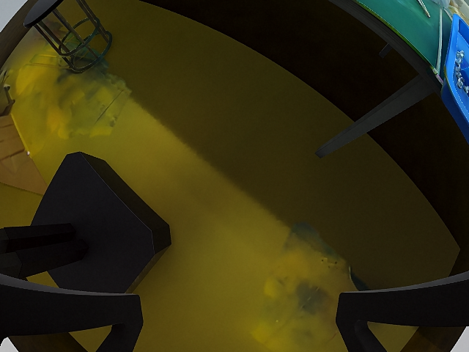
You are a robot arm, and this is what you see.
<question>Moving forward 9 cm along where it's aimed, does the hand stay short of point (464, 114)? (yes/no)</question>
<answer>no</answer>
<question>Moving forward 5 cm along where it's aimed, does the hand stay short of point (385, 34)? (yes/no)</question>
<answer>yes</answer>
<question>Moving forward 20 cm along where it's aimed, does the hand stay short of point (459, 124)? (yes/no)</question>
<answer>no</answer>
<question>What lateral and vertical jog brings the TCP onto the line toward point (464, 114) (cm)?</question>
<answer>Shift 27.2 cm to the right and 13.3 cm up.</answer>
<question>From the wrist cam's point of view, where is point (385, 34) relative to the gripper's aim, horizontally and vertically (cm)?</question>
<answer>That's 22.5 cm to the right and 28.1 cm up.</answer>
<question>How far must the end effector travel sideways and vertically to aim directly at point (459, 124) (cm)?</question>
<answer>That's 30.3 cm to the right and 13.4 cm up.</answer>
